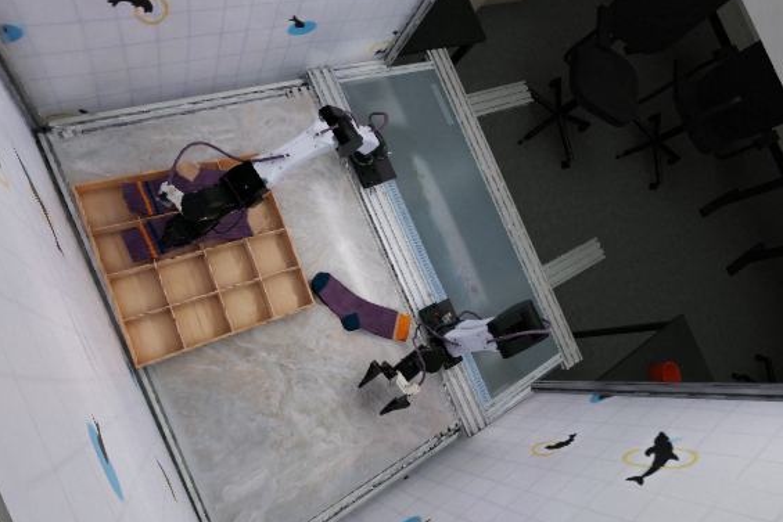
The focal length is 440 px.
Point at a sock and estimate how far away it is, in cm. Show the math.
Position in the image: (330, 288)
Edges: (314, 289), (407, 337)
Size in the image = sqrt((407 - 314)^2 + (337 - 289)^2) = 105 px
True size: about 30.8 cm
Depth = focal length * true size / size in the image = 440 * 30.8 / 105 = 129.1 cm
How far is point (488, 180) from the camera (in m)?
1.586
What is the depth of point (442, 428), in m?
1.317
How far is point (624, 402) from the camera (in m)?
1.150
